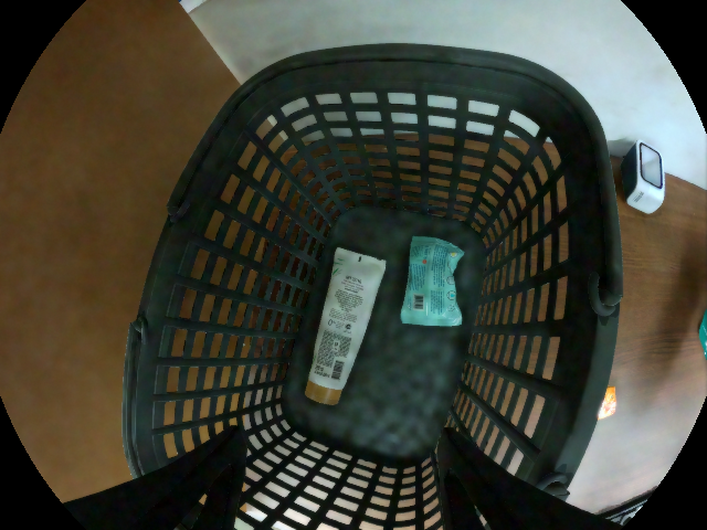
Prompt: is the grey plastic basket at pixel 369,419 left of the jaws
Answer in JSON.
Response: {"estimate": false}

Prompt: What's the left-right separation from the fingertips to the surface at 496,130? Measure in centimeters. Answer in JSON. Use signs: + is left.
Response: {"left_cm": -12.7}

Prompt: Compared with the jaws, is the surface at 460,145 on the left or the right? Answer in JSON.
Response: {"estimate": "right"}

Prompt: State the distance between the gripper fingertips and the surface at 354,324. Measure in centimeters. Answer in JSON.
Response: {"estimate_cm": 26.1}

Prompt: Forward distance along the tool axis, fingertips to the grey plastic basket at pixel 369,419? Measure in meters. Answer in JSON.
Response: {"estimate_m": 0.201}

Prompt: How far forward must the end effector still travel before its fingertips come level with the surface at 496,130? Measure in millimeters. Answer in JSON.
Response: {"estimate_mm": 139}

